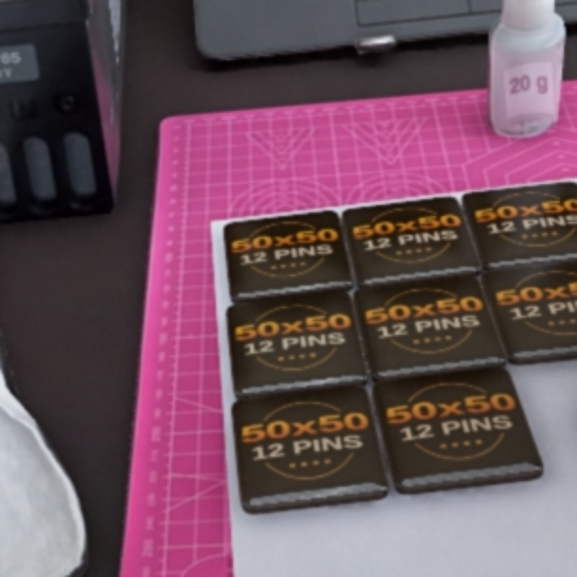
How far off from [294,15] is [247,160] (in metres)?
0.106

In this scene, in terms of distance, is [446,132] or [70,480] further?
[446,132]

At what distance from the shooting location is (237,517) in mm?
423

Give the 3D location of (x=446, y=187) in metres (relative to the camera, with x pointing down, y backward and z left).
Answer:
(-0.045, -0.551, -0.070)

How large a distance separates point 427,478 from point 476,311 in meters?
0.083

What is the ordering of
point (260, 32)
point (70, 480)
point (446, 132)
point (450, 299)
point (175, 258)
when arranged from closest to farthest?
point (70, 480) → point (450, 299) → point (175, 258) → point (446, 132) → point (260, 32)

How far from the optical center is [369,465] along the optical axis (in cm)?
42.8

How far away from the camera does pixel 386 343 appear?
0.470m

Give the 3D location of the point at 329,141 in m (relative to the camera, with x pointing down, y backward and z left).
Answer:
(-0.069, -0.583, -0.020)

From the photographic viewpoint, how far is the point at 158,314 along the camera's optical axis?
0.502m

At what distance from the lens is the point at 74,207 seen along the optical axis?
553mm

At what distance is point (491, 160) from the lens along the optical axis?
563 mm

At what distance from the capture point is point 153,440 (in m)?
0.452

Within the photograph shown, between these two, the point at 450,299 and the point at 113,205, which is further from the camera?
the point at 113,205

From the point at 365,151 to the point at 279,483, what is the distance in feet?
0.667

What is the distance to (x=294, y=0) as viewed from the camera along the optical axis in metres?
0.642
